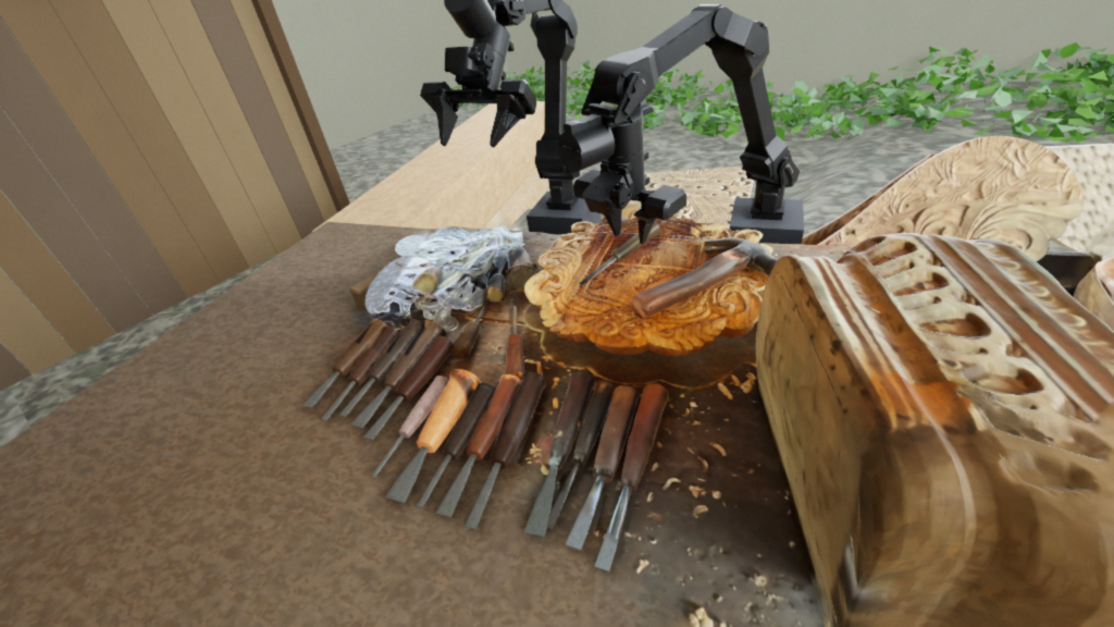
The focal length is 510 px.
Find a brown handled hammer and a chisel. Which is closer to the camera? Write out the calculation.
Brown handled hammer: at (705, 277), depth ≈ 75.8 cm
Chisel: at (431, 430), depth ≈ 66.4 cm
Comparison: 66.4 < 75.8
Closer to the camera: chisel
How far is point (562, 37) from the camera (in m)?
1.055
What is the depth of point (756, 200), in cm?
106.3
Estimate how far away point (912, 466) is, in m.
0.339
